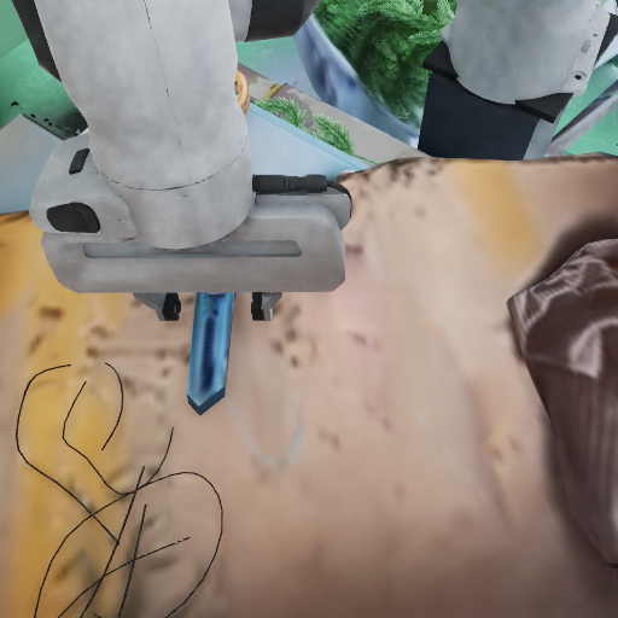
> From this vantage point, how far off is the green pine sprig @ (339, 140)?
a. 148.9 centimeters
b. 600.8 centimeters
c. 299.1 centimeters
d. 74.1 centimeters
d. 74.1 centimeters
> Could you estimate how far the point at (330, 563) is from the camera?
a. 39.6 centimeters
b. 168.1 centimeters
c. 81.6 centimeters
a. 39.6 centimeters
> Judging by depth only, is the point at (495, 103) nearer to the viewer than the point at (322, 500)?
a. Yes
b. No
b. No
